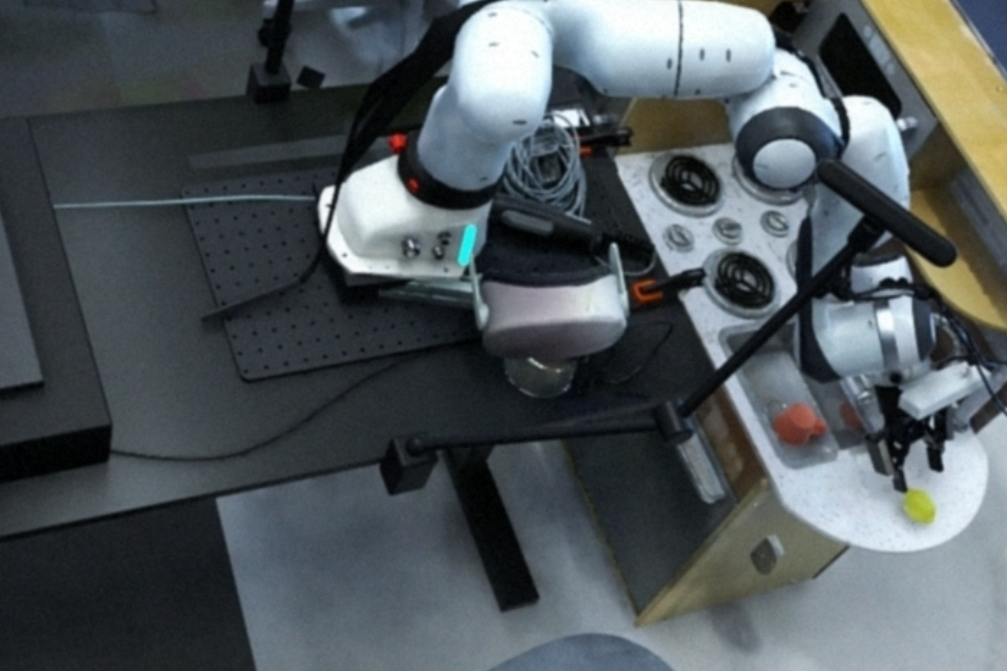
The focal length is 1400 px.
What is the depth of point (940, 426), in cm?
202.7
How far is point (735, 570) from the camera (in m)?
2.38
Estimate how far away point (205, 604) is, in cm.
226.4
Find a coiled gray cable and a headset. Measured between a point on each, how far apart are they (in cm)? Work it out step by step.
Coiled gray cable: pixel (552, 131), depth ≈ 198.9 cm
Headset: pixel (536, 303), depth ≈ 169.6 cm
Gap in the image plane ≈ 25.3 cm
Depth gap = 198.9 - 169.6 = 29.3 cm
Straight-line distance = √(gap in the image plane² + depth gap²) = √(25.3² + 29.3²) = 38.7 cm
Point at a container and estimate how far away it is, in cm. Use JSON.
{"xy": [559, 373], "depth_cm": 177.3}
